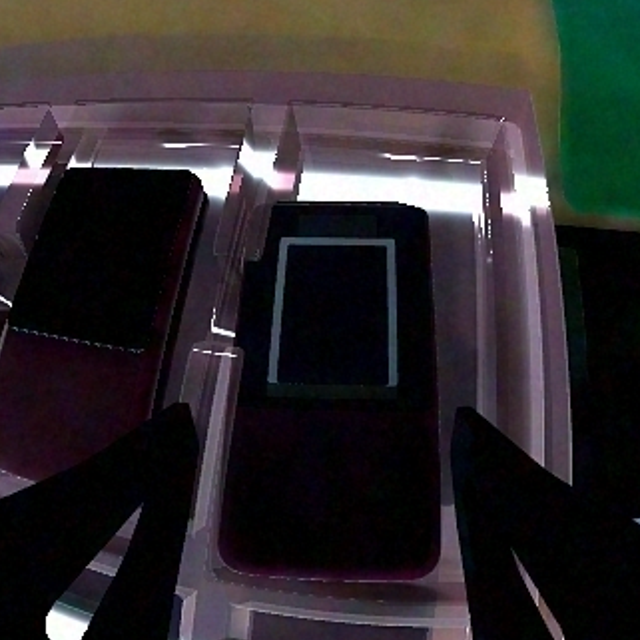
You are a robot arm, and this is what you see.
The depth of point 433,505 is 11.2cm.
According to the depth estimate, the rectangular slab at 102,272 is 13.7cm from the camera.
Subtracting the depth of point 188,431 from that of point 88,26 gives 9.8cm.
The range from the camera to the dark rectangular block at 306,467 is 11.7cm.
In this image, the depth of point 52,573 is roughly 5.2cm.
